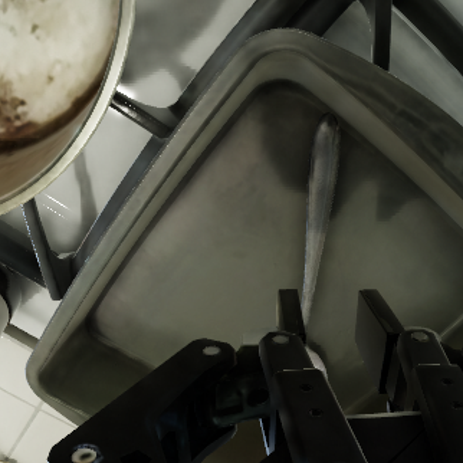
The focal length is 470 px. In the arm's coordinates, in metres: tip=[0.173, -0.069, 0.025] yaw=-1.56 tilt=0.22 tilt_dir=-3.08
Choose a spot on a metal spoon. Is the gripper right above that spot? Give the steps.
Metal spoon: pixel (331, 143)
Where the gripper would land: (308, 233)
Offset right in the image ≈ 0.008 m
Offset up in the image ≈ 0.044 m
Image right, in the arm's axes = (cos(yaw), sin(yaw)) = (cos(-1.56), sin(-1.56)) = (0.011, -1.000)
Image up, in the arm's axes = (-sin(yaw), cos(yaw)) = (1.000, 0.011)
Move = offset right × image right + offset up × image up = 0.008 × (0.011, -1.000) + 0.044 × (1.000, 0.011) = (0.044, -0.008) m
Target = tip + move = (0.173, -0.069) + (0.044, -0.008) = (0.217, -0.077) m
Length of the move = √(0.044² + (-0.008)²) = 0.045 m
Lined up (within 0.02 m)? 0.045 ≥ 0.02, so no
